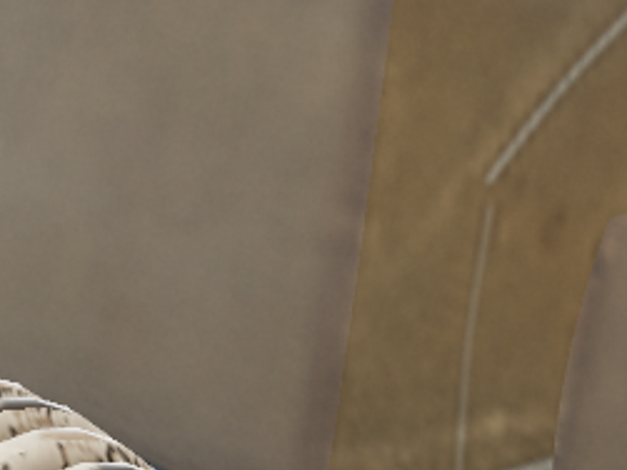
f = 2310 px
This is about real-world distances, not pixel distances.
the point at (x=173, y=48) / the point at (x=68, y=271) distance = 4.1 centimeters
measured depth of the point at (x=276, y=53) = 29.9 centimeters
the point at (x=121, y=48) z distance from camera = 31.6 centimeters
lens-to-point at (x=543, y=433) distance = 28.2 centimeters
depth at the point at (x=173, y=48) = 31.0 centimeters
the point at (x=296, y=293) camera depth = 30.5 centimeters
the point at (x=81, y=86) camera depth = 32.3 centimeters
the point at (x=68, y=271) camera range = 33.2 centimeters
